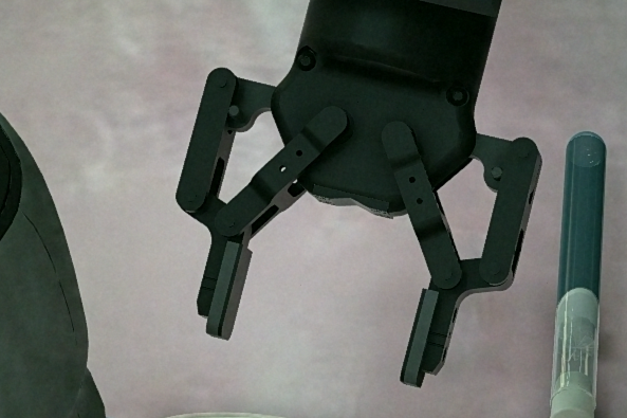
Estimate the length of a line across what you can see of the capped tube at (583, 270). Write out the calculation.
Real size ≈ 2.0 cm
Opposite edges: (558, 269), (601, 271)
Size in the image = sqrt((601 - 558)^2 + (271 - 269)^2) = 43 px
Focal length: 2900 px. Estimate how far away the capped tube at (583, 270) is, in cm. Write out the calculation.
Depth = focal length * real size / size in the image = 2900 * 2.0 / 43 = 134.9 cm
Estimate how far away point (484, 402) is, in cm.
133.2
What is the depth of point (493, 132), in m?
1.481
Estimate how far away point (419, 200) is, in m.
1.146
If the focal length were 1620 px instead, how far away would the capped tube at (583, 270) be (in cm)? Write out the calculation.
Depth = focal length * real size / size in the image = 1620 * 2.0 / 43 = 75.3 cm
